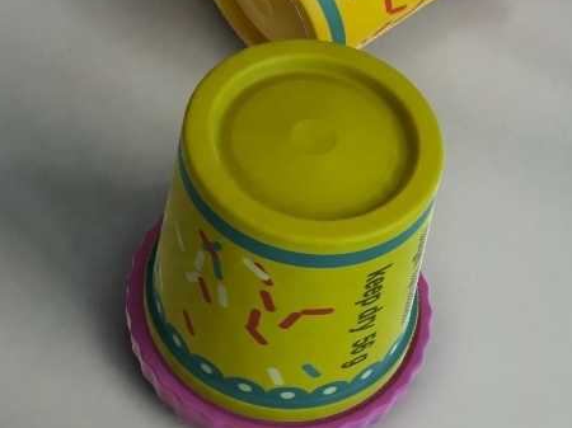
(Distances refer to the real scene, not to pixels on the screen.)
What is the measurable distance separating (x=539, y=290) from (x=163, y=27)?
95mm

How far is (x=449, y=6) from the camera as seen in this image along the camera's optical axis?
254 mm

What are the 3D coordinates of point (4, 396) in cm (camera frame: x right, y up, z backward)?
(-4.7, -3.0, -19.1)

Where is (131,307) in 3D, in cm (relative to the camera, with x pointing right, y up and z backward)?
(-2.6, -1.6, -19.4)

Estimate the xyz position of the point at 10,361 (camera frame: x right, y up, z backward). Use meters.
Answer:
(-0.047, -0.025, -0.195)

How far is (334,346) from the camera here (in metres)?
0.172

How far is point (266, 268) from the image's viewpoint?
0.157 m

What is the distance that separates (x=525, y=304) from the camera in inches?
8.36

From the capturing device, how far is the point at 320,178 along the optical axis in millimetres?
158

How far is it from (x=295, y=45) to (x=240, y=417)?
0.201ft

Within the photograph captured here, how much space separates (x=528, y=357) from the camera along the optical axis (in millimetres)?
206

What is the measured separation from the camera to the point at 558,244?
221 mm

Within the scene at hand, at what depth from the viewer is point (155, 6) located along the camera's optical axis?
0.802ft

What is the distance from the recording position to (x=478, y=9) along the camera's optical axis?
0.835ft
